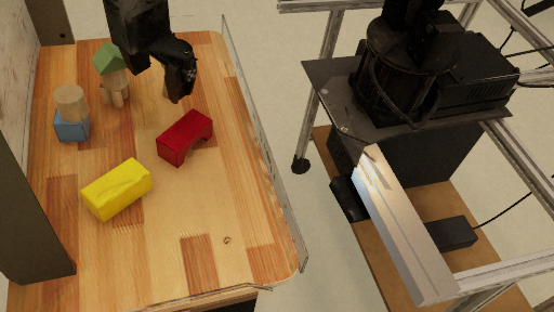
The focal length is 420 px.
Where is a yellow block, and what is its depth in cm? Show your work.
Location: (104, 204)
Opposite edges: (88, 208), (144, 168)
Size in pixels = √((144 - 88)² + (208 - 168)²) = 69 px
True size ≈ 6.3 cm
Depth = focal length · true size / size in pixels = 420 · 6.3 / 69 = 38.3 cm
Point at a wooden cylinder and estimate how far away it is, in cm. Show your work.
Location: (65, 104)
Opposite edges: (65, 84), (77, 122)
Size in pixels = √((77 - 65)² + (122 - 84)²) = 40 px
True size ≈ 4.0 cm
Depth = focal length · true size / size in pixels = 420 · 4.0 / 40 = 42.0 cm
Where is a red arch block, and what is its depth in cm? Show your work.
Location: (183, 135)
Opposite edges: (162, 158), (206, 117)
Size in pixels = √((206 - 162)² + (158 - 117)²) = 60 px
True size ≈ 6.6 cm
Depth = focal length · true size / size in pixels = 420 · 6.6 / 60 = 46.2 cm
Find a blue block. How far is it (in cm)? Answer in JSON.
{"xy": [66, 131], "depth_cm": 45.1}
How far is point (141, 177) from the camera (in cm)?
41.6
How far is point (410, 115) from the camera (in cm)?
50.7
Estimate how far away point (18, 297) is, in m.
0.358
